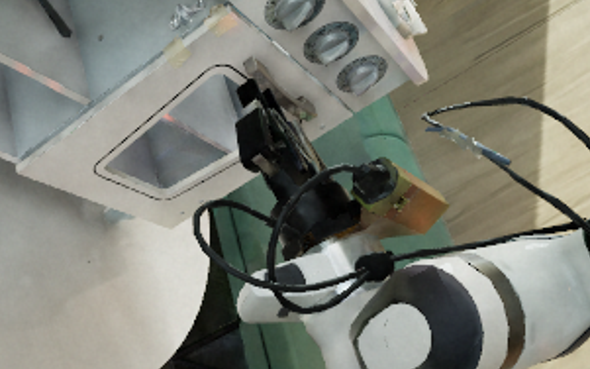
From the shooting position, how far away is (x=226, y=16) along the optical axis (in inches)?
25.23

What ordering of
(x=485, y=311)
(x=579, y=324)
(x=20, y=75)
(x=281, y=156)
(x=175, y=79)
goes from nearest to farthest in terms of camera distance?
(x=485, y=311), (x=579, y=324), (x=281, y=156), (x=175, y=79), (x=20, y=75)

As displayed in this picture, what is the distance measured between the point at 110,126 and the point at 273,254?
353 millimetres

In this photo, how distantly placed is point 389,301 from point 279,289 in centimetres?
8.1

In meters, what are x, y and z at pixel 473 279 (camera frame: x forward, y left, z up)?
(0.458, -0.117, -0.062)

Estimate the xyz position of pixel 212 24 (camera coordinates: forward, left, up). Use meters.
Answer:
(0.645, 0.075, 0.145)

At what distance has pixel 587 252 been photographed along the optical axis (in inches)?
19.40

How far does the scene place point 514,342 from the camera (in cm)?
45.9

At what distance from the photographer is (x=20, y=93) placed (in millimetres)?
762

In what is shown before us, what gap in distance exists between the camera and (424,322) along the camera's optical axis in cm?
44.9

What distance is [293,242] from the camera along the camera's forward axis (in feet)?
1.881

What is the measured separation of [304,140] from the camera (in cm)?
63.7

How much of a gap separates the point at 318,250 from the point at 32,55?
324 millimetres

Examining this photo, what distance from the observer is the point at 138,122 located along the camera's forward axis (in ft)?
2.385

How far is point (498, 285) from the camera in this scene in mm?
464

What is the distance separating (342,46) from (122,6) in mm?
225

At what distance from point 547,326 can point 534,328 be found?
0.016 metres

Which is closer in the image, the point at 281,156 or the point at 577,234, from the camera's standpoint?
the point at 577,234

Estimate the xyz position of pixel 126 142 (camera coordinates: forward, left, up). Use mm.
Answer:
(748, 180, 45)

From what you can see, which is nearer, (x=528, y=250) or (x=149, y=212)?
(x=528, y=250)

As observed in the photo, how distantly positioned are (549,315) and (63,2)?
0.574 m

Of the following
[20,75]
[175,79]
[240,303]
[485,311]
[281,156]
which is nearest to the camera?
[485,311]

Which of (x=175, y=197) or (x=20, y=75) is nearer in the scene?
(x=20, y=75)
